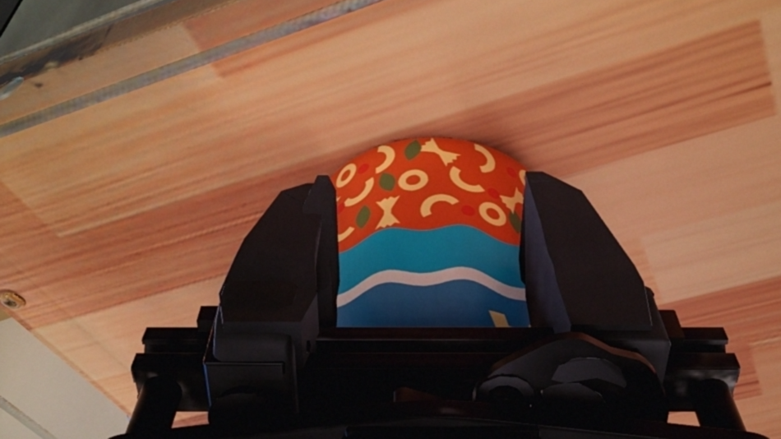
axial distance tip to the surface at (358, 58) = 1.2 inches.
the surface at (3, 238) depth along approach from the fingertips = 1.7 inches.
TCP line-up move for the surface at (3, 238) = 4.5 inches to the left, 1.3 inches down.
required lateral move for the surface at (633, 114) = Right.
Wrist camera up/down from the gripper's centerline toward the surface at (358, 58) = Up.
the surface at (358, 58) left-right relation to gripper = Left.
